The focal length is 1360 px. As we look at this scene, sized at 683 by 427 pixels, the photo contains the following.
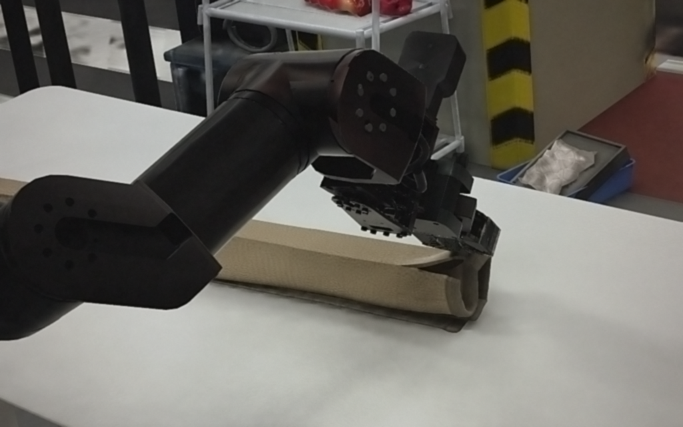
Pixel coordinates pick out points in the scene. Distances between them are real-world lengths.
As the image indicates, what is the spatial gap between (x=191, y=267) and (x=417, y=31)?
0.403m

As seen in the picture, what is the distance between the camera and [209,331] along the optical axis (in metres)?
1.352

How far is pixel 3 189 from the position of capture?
1.564 metres

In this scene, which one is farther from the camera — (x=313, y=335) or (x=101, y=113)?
(x=101, y=113)

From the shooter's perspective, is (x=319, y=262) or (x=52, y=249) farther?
(x=319, y=262)

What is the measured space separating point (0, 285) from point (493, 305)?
64.3 cm

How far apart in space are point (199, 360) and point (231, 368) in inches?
1.46

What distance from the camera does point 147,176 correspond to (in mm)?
906

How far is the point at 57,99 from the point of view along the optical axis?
198.3 cm

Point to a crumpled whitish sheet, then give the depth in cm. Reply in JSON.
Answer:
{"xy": [555, 183], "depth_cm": 325.7}

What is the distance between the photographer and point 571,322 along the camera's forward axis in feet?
4.256

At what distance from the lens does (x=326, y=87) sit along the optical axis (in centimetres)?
94.4

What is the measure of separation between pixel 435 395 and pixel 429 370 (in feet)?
0.132

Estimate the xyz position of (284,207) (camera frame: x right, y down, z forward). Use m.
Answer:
(-0.067, -0.007, 1.586)

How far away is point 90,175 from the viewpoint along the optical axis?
1.725 metres

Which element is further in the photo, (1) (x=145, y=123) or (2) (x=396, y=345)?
(1) (x=145, y=123)

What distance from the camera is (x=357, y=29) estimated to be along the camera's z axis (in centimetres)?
321.9

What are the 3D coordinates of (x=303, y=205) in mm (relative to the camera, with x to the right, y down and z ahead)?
(-45, -9, 1584)
